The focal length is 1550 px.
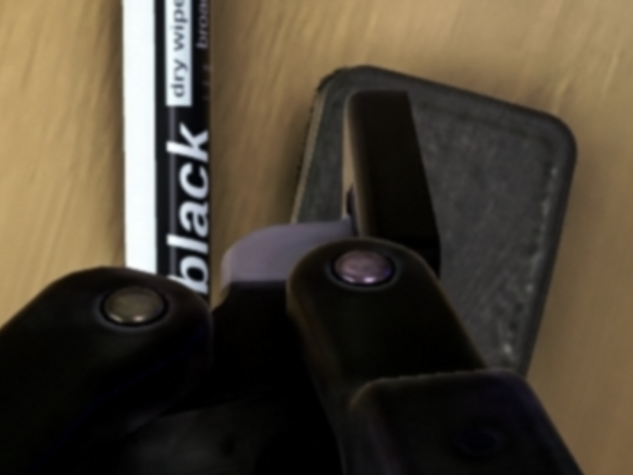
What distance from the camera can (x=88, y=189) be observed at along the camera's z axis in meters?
0.307

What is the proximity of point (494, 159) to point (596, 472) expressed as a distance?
0.233 ft

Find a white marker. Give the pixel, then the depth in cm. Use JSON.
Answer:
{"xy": [171, 194], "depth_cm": 28.9}

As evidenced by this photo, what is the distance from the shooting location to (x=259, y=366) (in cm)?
12.2

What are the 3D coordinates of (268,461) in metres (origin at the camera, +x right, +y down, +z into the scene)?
(-0.004, 0.018, 0.123)

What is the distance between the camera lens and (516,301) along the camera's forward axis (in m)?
0.279

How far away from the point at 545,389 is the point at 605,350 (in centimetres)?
1.4

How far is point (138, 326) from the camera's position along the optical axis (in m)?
0.117

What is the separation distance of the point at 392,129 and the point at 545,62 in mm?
160

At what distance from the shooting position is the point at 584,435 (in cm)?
30.8

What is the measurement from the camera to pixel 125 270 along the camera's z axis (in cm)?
12.4

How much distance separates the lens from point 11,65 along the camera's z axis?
306mm

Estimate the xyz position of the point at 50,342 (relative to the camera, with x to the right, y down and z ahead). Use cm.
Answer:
(-2.0, 0.8, 11.4)

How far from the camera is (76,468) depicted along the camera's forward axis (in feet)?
0.352

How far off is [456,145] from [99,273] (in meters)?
0.163
